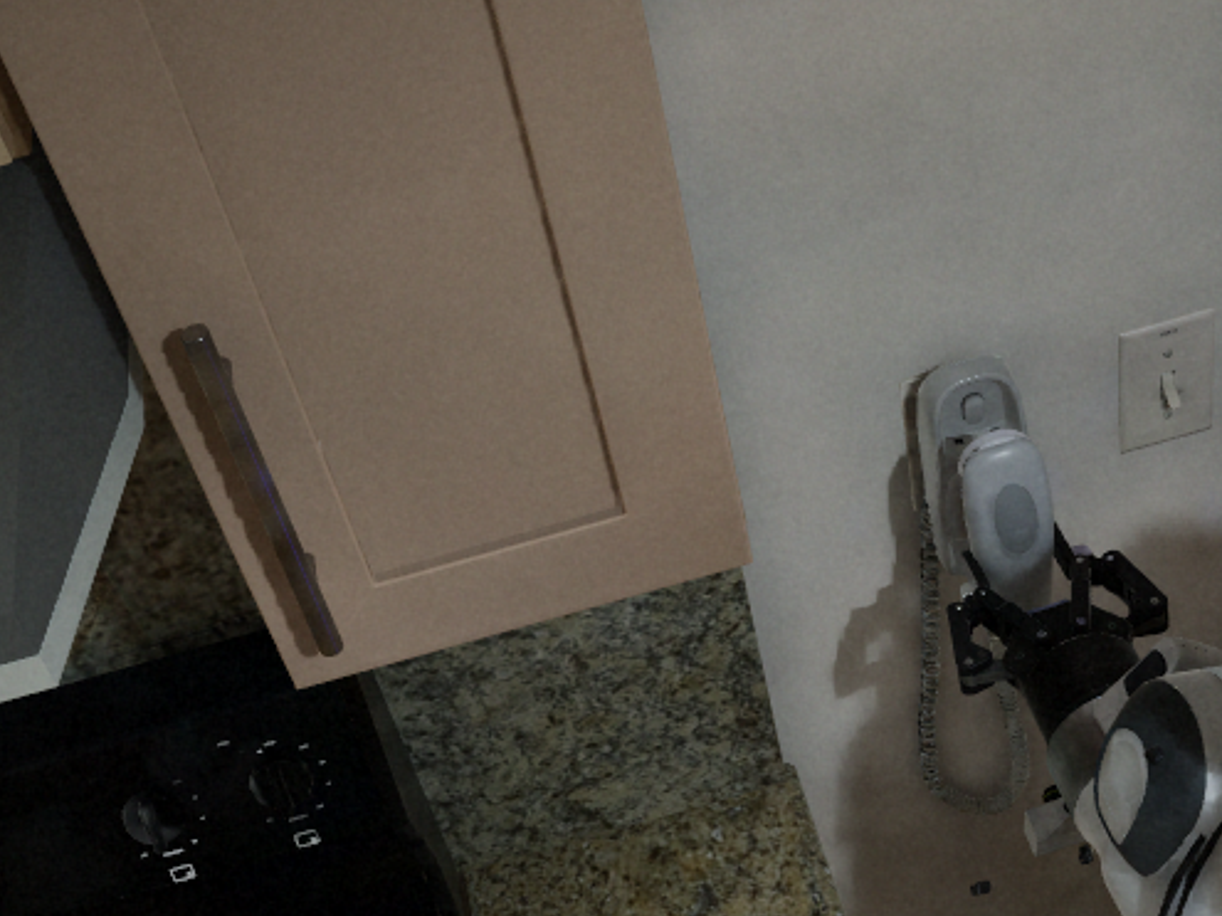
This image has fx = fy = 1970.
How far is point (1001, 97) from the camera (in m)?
1.224
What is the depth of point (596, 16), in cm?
77.6
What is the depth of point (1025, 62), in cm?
121.0
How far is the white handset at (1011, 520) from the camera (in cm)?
126.2
